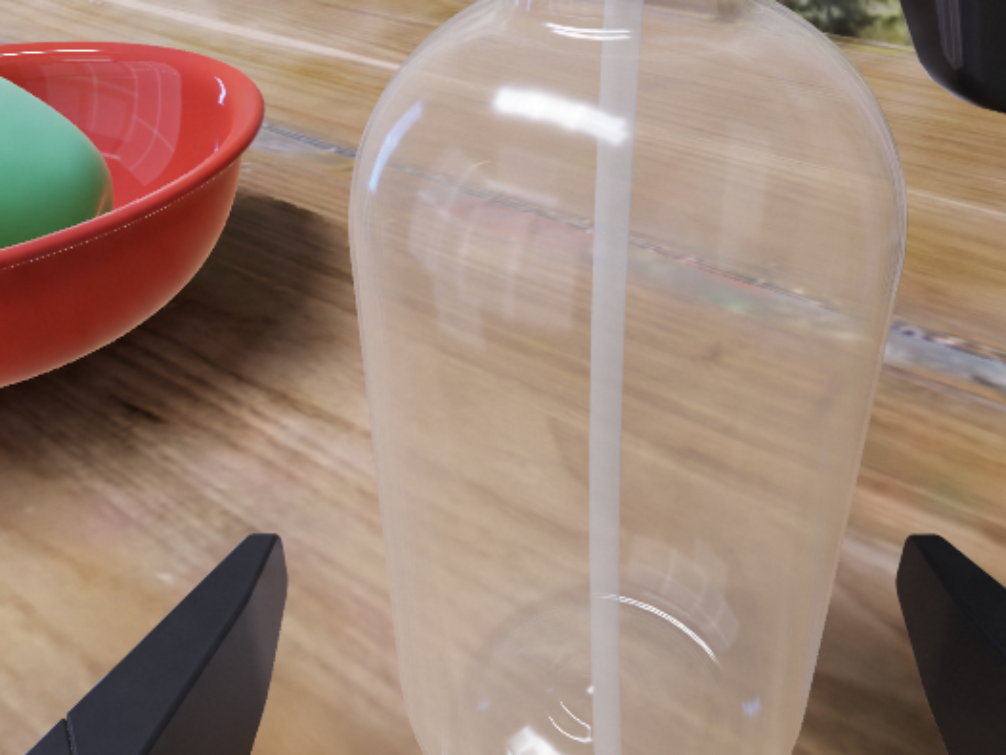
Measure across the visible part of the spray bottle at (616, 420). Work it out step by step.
Real span ≈ 5.3 cm
Edges: (369, 416), (867, 425)
Apparent span = √((867 − 369)² + (425 − 416)²) = 498 px
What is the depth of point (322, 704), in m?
0.152
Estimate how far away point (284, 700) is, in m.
0.153
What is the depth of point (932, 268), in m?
0.276
